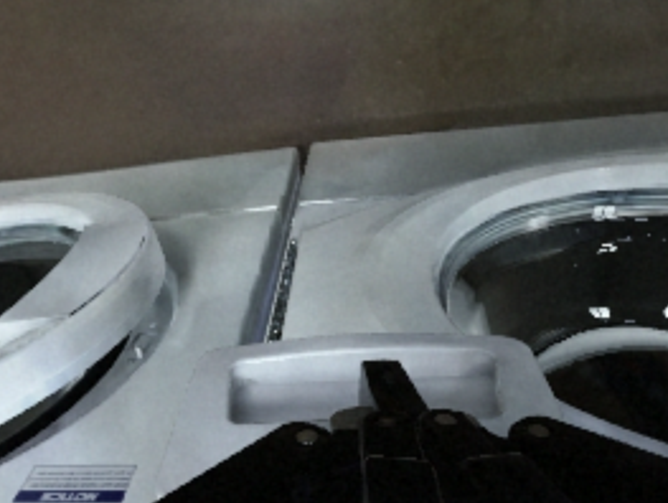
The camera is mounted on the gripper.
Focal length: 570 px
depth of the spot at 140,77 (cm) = 96
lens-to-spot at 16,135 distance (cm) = 100
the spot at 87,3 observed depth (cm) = 91
